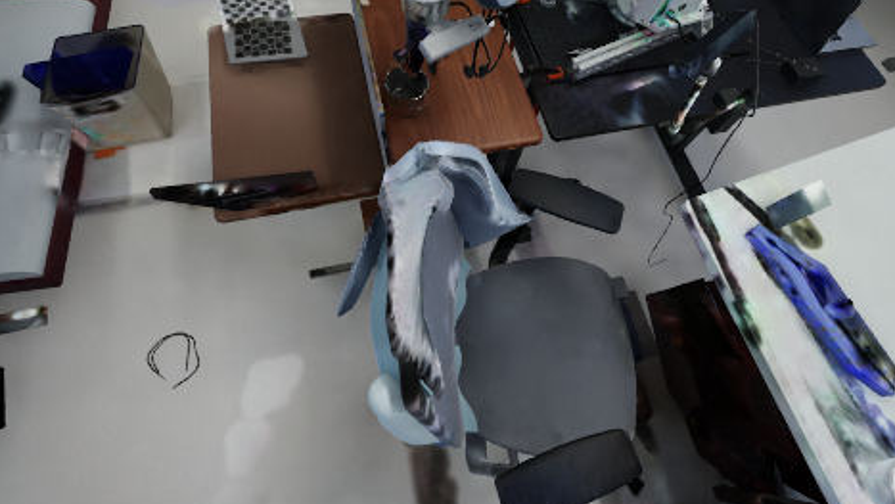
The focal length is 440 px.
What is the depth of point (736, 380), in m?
1.273
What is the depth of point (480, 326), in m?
1.108
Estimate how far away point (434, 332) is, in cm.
71.2
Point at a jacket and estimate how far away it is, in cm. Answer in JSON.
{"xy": [397, 307], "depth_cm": 57.1}
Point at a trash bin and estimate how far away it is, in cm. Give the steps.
Location: (119, 100)
Edges: (88, 32), (105, 145)
Span in pixels = sqrt((105 - 88)^2 + (145 - 32)^2) = 114 px
Actual span: about 41.8 cm
Distance = focal length * actual span / span in pixels = 440 * 41.8 / 114 = 161.3 cm
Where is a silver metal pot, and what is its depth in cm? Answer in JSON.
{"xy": [397, 87], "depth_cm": 102.4}
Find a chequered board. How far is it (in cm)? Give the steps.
Location: (250, 18)
Edges: (222, 30), (296, 19)
Span in pixels = sqrt((296 - 222)^2 + (30 - 19)^2) = 75 px
Actual span: about 19.4 cm
Distance = focal length * actual span / span in pixels = 440 * 19.4 / 75 = 113.8 cm
